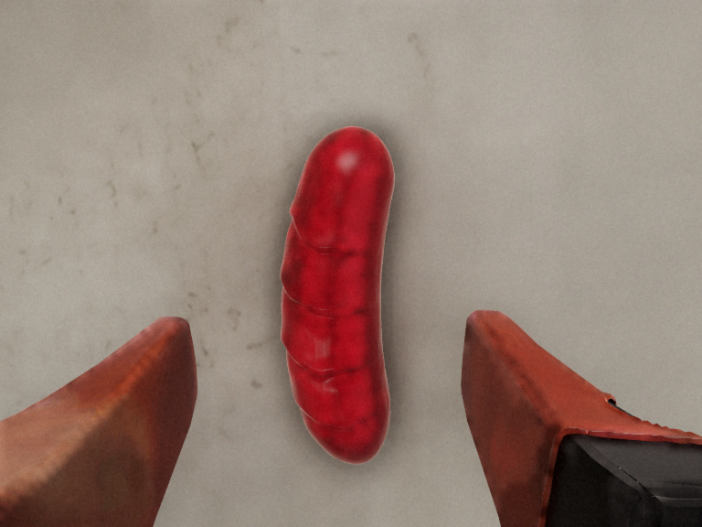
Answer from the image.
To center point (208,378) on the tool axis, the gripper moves 40 mm left and 37 mm down.
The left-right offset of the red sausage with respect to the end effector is 1 mm right.
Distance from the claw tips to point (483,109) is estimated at 93 mm.
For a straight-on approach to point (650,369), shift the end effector 102 mm right and 36 mm down.
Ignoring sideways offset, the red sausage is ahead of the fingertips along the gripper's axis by 19 mm.
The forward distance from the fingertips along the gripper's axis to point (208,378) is 41 mm.
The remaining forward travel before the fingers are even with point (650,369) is 41 mm.
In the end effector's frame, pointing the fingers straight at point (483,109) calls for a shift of 47 mm right and 41 mm up.
